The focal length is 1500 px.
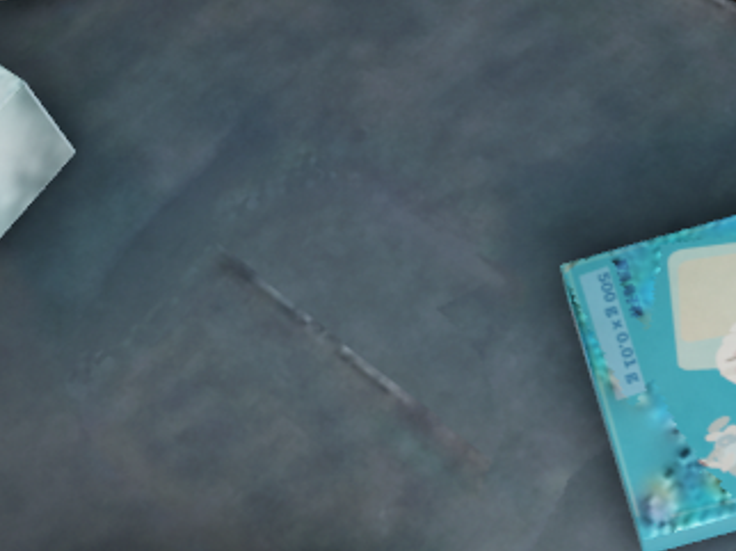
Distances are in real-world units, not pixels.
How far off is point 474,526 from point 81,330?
0.217 metres

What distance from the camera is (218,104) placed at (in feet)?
2.524

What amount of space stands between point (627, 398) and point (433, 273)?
0.120 meters

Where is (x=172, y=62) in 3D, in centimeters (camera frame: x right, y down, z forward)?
(-10.1, -11.0, 78.6)

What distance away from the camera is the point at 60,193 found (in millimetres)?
764

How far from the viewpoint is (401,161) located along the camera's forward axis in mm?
734

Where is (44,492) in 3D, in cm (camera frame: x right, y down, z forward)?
(-15.0, 10.1, 69.5)

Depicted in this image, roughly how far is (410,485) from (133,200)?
209 mm

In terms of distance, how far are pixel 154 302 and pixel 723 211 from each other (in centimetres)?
27.2

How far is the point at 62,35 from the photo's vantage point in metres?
0.807

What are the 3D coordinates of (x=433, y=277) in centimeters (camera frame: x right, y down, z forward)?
(3.1, 0.1, 70.4)

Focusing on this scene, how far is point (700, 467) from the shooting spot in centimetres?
61.5

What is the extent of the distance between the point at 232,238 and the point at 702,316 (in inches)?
9.11

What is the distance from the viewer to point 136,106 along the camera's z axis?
2.554 feet

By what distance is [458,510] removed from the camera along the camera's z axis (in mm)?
653

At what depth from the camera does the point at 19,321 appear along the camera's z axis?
29.01 inches

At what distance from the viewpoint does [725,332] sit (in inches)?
25.11
